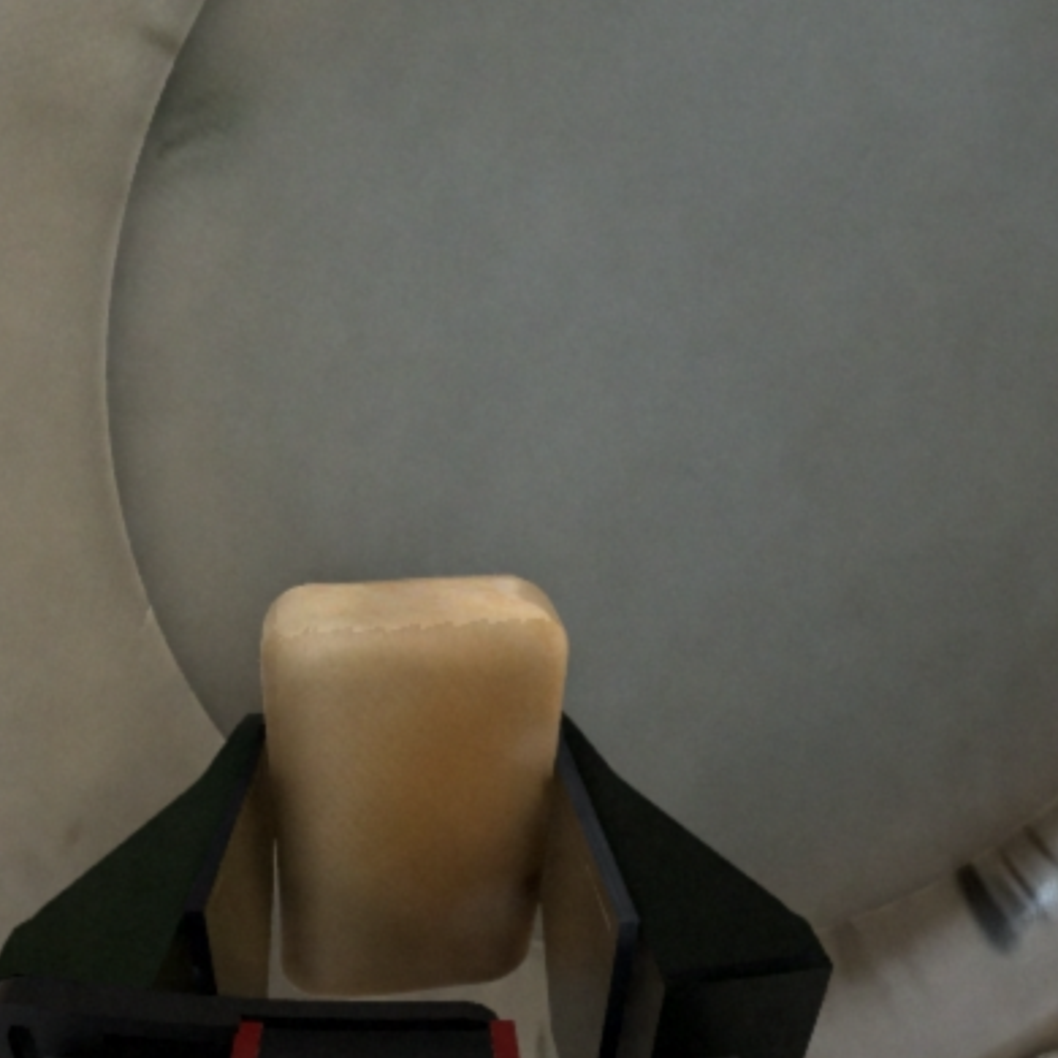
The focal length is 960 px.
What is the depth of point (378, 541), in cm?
23.8
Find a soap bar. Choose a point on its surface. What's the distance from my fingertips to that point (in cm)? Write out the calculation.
Where the fingertips would meet: pixel (408, 771), depth: about 17.8 cm
Soap bar: pixel (457, 676), depth: about 14.3 cm
Forward = object depth - fingertip depth = 14.3 - 17.8 = -3.5 cm
Right of the fingertips: about 0.7 cm
Down from the fingertips: about -2.6 cm
Total distance = sqrt(forward^2 + right^2 + down^2) = sqrt((-3.5)^2 + 0.7^2 + (-2.6)^2) = 4.4 cm
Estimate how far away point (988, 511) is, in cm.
24.9
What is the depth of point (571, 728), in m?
0.166
